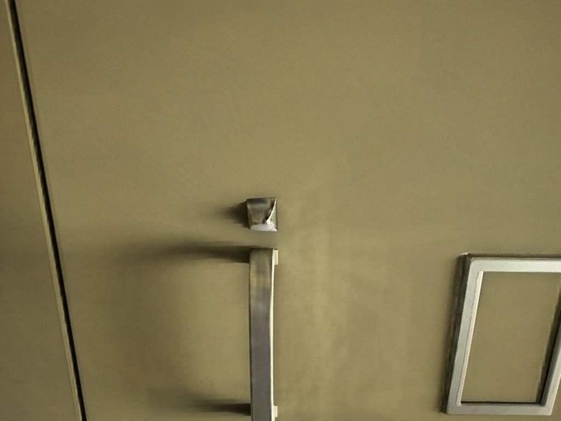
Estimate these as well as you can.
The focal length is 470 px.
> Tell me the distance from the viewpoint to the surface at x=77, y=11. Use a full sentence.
Seen from the camera, the surface at x=77, y=11 lies at a depth of 0.177 meters.
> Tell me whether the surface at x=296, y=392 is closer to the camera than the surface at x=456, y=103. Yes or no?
No.
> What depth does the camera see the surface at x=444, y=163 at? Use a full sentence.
The photo places the surface at x=444, y=163 at a depth of 0.195 meters.
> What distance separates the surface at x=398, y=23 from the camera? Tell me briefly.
The surface at x=398, y=23 sits 0.177 meters from the camera.
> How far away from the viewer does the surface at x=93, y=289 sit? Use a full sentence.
Seen from the camera, the surface at x=93, y=289 lies at a depth of 0.217 meters.
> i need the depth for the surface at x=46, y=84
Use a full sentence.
The surface at x=46, y=84 lies at roughly 0.186 meters from the camera.
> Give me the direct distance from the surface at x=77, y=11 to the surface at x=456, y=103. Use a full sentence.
Measured point to point, the surface at x=77, y=11 and the surface at x=456, y=103 are 0.150 meters apart.
